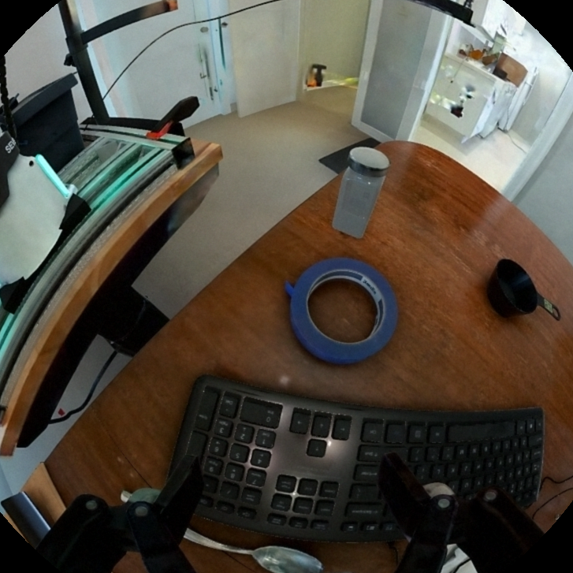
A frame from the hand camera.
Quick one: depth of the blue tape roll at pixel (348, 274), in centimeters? 26.1 cm
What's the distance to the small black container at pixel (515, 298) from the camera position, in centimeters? 26.6 cm
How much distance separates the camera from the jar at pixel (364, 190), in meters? 0.235 m
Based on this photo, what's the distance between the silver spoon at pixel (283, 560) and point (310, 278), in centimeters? 29.6 cm
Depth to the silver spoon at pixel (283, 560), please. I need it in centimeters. 13.3 cm
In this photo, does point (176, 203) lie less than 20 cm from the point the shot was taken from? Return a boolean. False
